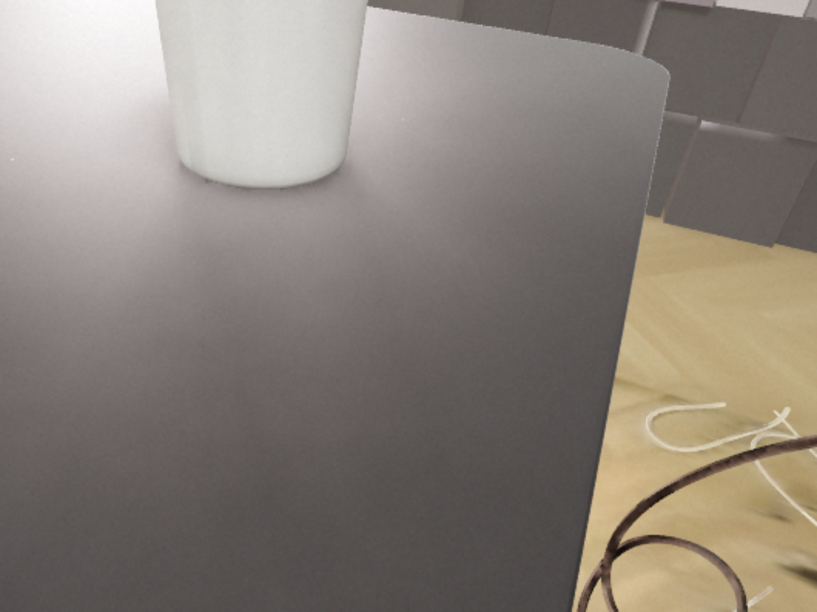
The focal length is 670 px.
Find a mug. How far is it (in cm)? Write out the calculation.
Position in the image: (262, 107)
Endpoints: (155, 11), (366, 11)
Size in pixels = 366 − 155 = 211 px
True size ≈ 7.2 cm
Distance = focal length × true size / size in pixels = 670 × 7.2 / 211 = 22.9 cm
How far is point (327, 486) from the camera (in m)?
0.142
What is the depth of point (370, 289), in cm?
20.4
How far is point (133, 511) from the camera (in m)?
0.135
